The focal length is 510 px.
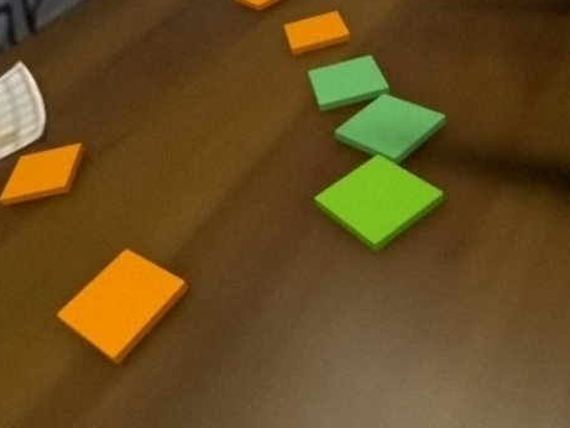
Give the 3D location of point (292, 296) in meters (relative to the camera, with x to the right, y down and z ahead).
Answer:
(0.002, 0.021, 0.131)

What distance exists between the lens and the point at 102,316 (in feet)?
0.441

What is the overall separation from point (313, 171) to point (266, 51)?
0.296 feet

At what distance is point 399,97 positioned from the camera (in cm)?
18.1

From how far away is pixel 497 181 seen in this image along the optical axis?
143mm

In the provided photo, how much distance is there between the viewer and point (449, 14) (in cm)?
21.7

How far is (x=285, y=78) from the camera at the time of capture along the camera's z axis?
20.7 centimetres

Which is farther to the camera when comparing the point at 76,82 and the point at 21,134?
the point at 76,82

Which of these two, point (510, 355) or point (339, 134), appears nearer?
point (510, 355)

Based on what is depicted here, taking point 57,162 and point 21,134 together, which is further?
point 21,134

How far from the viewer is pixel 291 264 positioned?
138 mm

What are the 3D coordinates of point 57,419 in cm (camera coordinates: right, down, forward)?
(-5.3, 4.8, 12.0)

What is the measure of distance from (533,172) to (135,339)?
0.382 ft

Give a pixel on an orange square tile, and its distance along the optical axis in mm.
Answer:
(320,32), 222 mm

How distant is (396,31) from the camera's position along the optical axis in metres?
0.216

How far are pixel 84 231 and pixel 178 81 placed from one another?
91mm

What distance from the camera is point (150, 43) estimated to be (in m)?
0.261

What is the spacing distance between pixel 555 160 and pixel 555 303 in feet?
0.161

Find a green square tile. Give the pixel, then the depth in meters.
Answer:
(350,87), 0.186 meters
